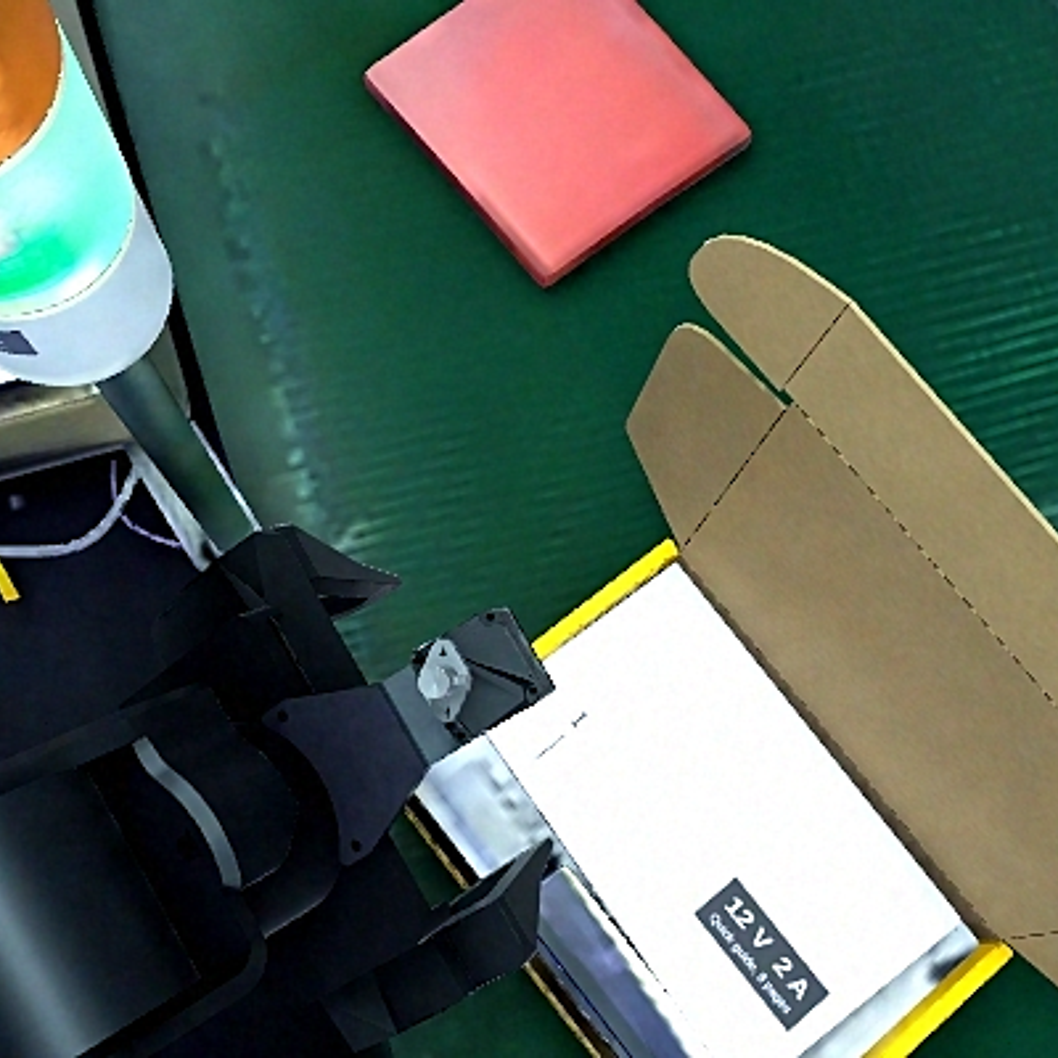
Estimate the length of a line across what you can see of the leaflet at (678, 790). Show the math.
Actual size ≈ 17.2 cm
Edges: (563, 646), (854, 1009)
Size in the image = sqrt((854 - 563)^2 + (1009 - 646)^2) = 465 px
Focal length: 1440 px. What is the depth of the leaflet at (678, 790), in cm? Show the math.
Distance from the camera = focal length * actual size / size in the image = 1440 * 17.2 / 465 = 53.3 cm
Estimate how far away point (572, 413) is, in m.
0.626
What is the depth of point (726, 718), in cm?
55.3
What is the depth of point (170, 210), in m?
0.631
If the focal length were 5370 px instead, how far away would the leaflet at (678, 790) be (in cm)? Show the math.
Distance from the camera = focal length * actual size / size in the image = 5370 * 17.2 / 465 = 198.6 cm
